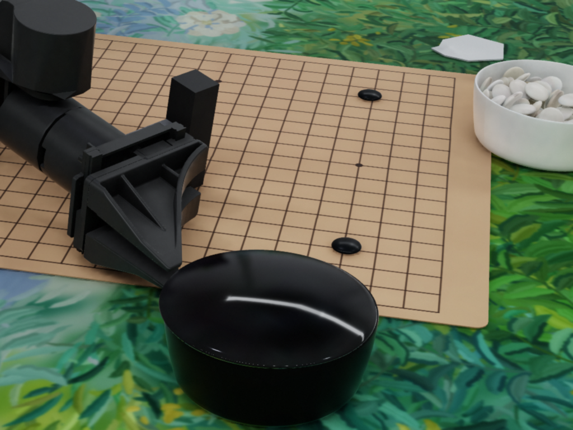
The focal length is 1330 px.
[INFO] the black bowl lid located at <261, 325> observed depth (metres): 0.77
[INFO] z offset the spot at pixel <485, 167> from the spot at pixel <342, 349> (metres): 0.33
[INFO] est. distance the spot at pixel <342, 349> to the spot at pixel <485, 167> (metres): 0.37
[INFO] the black bowl lid located at <261, 325> ↔ the spot at pixel <28, 286> distance (metres): 0.21
[INFO] the spot at pixel <28, 286> distance from viewpoint (metres): 0.90
